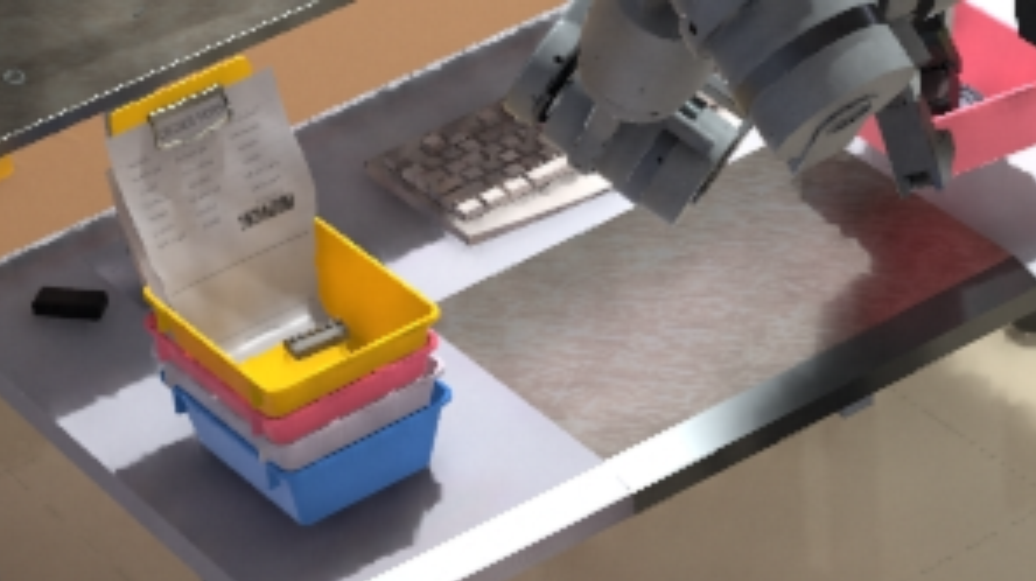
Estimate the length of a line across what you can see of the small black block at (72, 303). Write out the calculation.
Physical span ≈ 6.1 cm
Edges: (35, 300), (108, 306)
Apparent span = sqrt((108 - 35)^2 + (306 - 300)^2) = 73 px
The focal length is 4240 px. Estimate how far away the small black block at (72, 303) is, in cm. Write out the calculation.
Depth = focal length * physical span / apparent span = 4240 * 6.1 / 73 = 354.3 cm
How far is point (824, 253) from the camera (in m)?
3.394
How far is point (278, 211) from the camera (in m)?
3.219
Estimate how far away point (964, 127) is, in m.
3.319
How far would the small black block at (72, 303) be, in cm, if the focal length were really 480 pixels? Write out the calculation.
Depth = focal length * physical span / apparent span = 480 * 6.1 / 73 = 40.1 cm
